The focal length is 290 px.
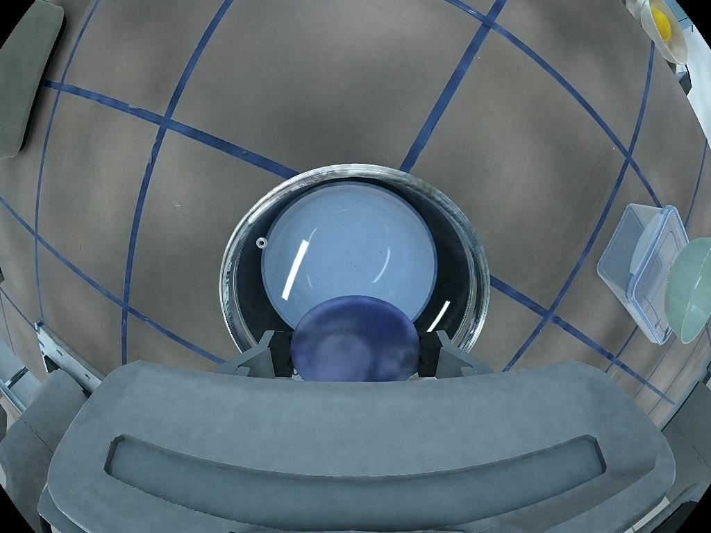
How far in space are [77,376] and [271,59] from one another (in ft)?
1.986

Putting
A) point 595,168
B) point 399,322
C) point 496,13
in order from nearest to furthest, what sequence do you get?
point 399,322
point 496,13
point 595,168

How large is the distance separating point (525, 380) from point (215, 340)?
31.9 centimetres

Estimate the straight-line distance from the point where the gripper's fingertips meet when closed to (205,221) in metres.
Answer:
0.206

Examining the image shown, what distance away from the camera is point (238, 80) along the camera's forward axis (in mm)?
213

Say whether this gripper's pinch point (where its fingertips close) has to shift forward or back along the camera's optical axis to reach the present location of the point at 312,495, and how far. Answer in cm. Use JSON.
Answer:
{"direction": "back", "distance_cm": 9.1}

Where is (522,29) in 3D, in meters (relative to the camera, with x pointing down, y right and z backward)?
(-0.247, 0.174, -0.190)

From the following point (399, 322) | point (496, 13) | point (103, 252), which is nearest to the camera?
point (399, 322)

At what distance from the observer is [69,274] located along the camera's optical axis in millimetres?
276

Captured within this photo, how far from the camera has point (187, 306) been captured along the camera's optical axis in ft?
0.950

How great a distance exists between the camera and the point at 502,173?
0.803 ft

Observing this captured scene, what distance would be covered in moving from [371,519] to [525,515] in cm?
3.5

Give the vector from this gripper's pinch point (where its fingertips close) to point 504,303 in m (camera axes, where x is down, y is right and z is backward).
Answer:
(0.003, 0.167, -0.147)

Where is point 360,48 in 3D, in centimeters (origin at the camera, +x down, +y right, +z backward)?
(-19.6, 0.4, -20.7)

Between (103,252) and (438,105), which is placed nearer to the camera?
(438,105)

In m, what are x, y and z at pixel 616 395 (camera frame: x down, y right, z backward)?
(0.044, 0.089, -0.062)

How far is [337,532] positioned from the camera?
33 millimetres

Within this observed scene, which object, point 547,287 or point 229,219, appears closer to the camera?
point 229,219

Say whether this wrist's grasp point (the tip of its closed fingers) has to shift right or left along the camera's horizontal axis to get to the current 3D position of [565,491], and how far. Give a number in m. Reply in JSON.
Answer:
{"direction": "right", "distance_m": 0.052}

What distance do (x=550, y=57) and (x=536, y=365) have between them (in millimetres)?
384

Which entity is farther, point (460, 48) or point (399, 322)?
point (460, 48)

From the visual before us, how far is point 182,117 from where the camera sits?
0.222 metres

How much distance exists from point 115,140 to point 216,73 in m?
0.146

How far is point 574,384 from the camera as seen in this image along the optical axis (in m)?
0.076

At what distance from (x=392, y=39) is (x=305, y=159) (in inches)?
5.58

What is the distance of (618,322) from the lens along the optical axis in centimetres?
30.9

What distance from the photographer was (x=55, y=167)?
22.3 cm
